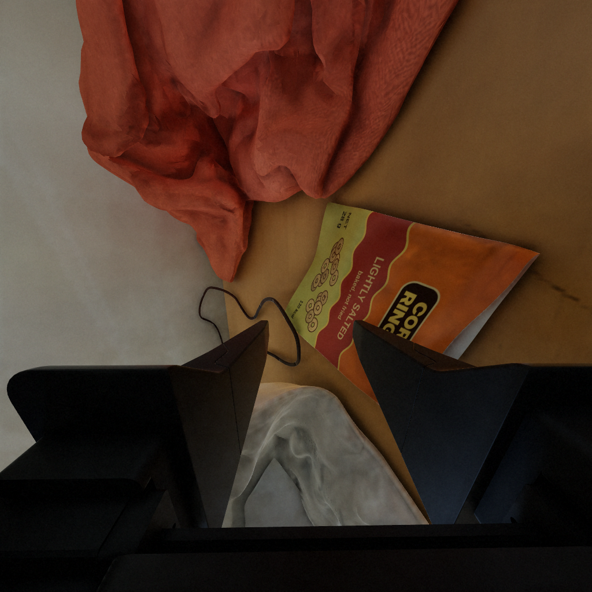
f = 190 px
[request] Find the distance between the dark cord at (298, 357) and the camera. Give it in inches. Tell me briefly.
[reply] In camera coordinates, the dark cord at (298, 357) has a depth of 7.9 inches.
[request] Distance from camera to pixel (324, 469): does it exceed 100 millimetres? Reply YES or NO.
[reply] YES
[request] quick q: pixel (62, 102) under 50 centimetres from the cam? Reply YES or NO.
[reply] YES
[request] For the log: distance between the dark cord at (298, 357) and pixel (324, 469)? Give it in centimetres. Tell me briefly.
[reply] A straight line from the dark cord at (298, 357) to pixel (324, 469) would be 14.1 centimetres long.
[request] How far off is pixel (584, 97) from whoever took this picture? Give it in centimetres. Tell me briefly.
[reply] Along the camera's viewing axis, pixel (584, 97) is 7.6 centimetres out.
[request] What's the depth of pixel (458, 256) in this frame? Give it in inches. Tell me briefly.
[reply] In camera coordinates, pixel (458, 256) has a depth of 4.3 inches.
